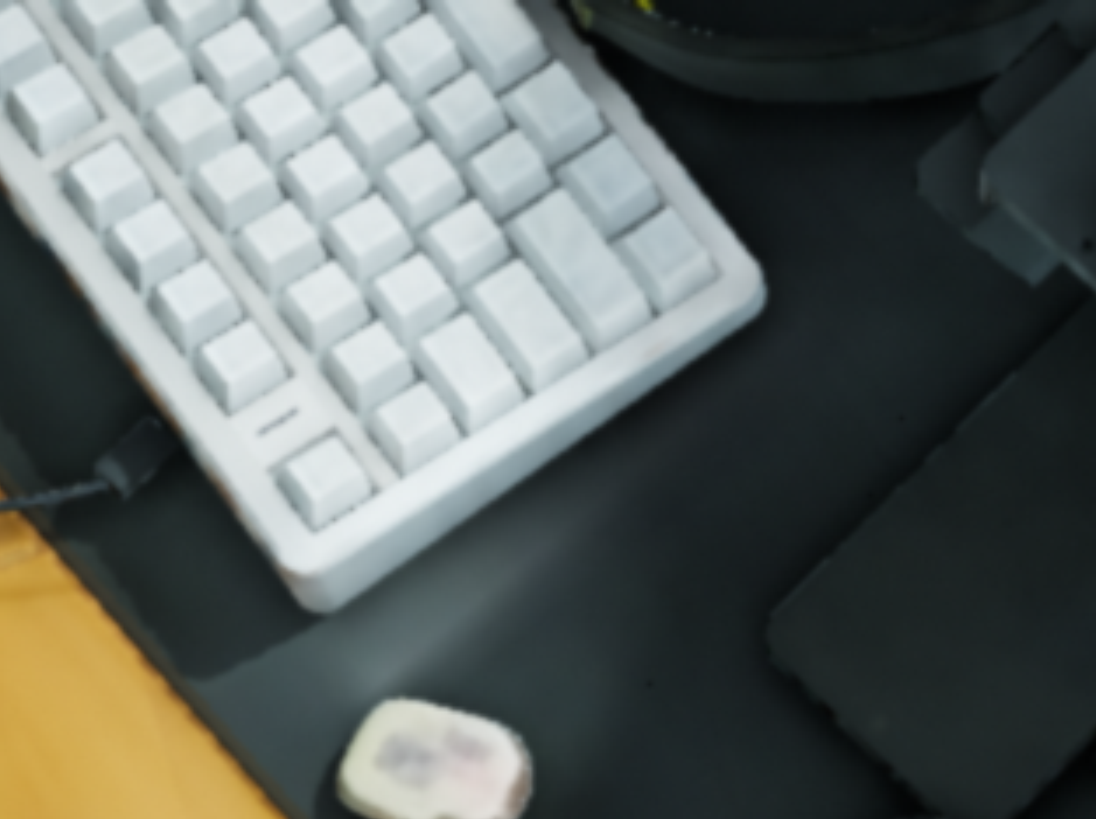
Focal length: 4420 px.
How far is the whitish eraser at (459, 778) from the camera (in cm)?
106.4
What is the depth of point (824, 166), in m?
1.101
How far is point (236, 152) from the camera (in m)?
1.062
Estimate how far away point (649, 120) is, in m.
1.105
